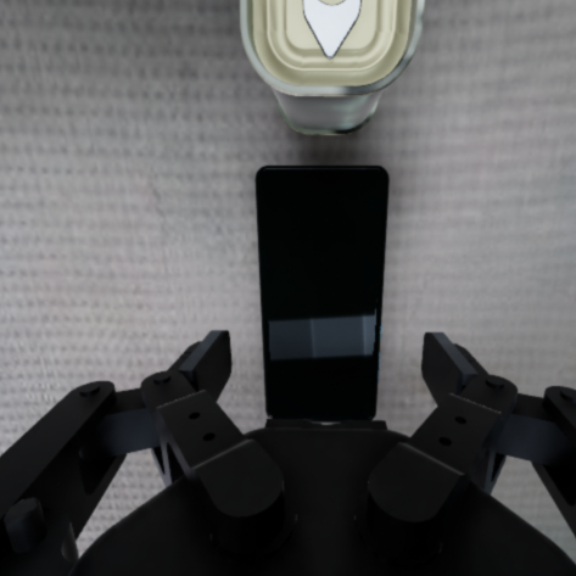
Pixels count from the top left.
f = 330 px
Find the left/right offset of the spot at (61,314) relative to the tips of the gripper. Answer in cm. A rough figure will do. 19 centimetres to the left.
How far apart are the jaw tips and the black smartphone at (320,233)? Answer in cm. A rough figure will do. 7 centimetres.
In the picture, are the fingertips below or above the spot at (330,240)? Below.
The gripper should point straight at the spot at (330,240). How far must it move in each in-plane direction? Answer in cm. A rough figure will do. 0 centimetres to the right, then 4 centimetres up.
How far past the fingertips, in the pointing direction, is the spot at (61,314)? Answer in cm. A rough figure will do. 8 centimetres.
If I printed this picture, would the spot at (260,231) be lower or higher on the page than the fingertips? Higher.
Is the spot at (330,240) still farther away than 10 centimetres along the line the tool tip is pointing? No.
